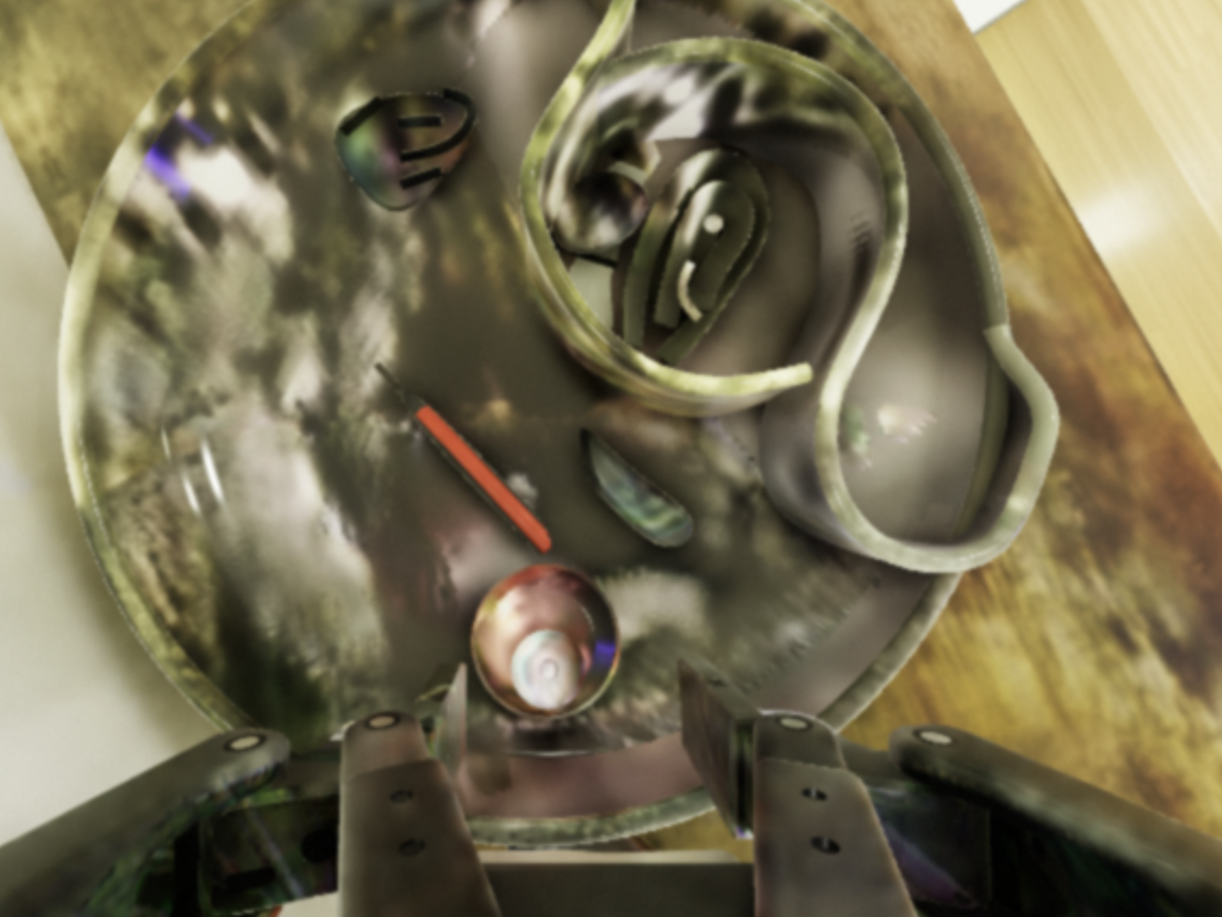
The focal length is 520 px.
the round stepped knob width estimate (inches) = 2
